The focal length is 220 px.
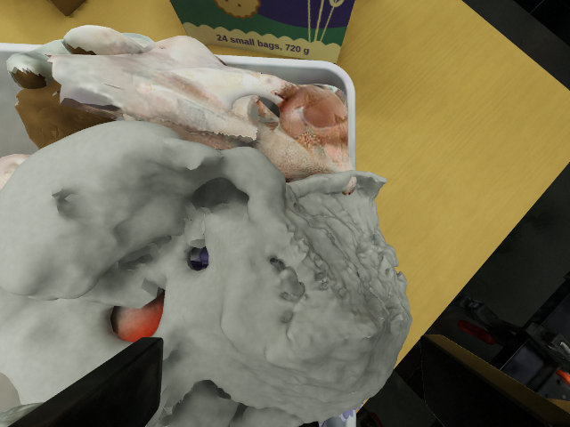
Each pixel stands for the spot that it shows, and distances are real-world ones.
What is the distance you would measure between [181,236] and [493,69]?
1.684 feet

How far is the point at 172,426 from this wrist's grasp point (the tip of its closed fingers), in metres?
0.064

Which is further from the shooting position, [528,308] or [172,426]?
[528,308]

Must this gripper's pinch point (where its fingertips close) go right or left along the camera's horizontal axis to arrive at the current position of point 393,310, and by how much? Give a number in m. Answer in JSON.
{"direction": "right", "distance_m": 0.052}

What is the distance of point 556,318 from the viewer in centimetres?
30.9

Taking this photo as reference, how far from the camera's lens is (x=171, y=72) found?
115mm

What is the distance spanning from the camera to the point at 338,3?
0.857 feet

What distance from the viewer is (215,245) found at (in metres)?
0.104

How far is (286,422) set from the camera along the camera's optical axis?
0.116 metres

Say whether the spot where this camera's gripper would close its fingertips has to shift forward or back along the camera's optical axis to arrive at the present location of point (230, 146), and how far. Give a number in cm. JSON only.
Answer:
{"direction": "forward", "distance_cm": 4.7}

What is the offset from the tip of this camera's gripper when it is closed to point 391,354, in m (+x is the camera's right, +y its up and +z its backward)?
(0.050, -0.016, -0.023)

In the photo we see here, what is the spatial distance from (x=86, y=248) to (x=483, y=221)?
437mm

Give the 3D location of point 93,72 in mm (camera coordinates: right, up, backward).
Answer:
(-88, 65, -101)

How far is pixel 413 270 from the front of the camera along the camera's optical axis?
1.025 feet

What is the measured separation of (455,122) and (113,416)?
45.8cm

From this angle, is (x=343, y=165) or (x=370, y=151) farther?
(x=370, y=151)

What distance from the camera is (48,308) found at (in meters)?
0.105

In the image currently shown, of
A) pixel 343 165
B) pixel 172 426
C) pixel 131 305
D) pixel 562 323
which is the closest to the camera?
pixel 172 426

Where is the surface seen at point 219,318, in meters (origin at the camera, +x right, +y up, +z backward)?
(-0.027, -0.043, -0.090)

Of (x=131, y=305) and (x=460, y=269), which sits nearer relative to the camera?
(x=131, y=305)

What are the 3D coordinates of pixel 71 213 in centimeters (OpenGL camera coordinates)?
(-8.0, 0.0, -8.3)

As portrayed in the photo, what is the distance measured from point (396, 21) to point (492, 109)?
20.6cm

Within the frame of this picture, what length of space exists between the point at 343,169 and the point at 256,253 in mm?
87

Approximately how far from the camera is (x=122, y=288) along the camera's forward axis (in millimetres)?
112

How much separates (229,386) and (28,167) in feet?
0.393

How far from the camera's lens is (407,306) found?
0.126m

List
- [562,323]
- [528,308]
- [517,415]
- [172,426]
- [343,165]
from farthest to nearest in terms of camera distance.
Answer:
[528,308] → [562,323] → [343,165] → [172,426] → [517,415]
